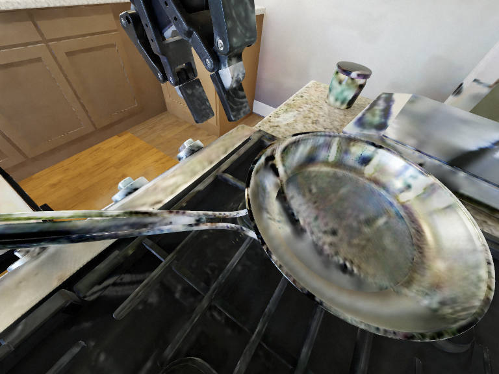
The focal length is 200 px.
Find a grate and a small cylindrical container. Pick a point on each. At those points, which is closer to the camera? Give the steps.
Grate: at (108, 274), depth ≈ 21.0 cm
Small cylindrical container: at (352, 75), depth ≈ 48.0 cm
Compare the depths: 21.0 < 48.0
Closer: grate
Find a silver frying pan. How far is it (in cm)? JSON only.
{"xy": [405, 253], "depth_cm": 24.0}
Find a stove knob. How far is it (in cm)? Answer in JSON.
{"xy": [123, 187], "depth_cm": 28.8}
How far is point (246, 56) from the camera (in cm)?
166.2
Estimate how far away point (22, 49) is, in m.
1.100
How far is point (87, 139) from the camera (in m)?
1.612
